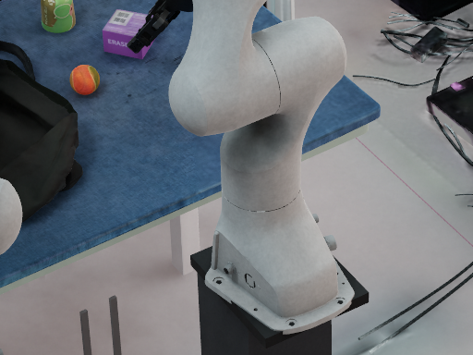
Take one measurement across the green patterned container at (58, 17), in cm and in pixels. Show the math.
Real size ≈ 5.4 cm
Opposite edges: (41, 19), (74, 16)
Apparent size = sqrt((74 - 41)^2 + (19 - 16)^2) = 33 px
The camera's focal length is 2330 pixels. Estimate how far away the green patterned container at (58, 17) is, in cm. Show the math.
Depth = focal length * real size / apparent size = 2330 * 5.4 / 33 = 381.3 cm
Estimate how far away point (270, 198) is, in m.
3.180
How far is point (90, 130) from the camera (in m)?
3.587
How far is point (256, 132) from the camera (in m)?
3.159
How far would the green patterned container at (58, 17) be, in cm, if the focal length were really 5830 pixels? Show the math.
Depth = focal length * real size / apparent size = 5830 * 5.4 / 33 = 954.0 cm
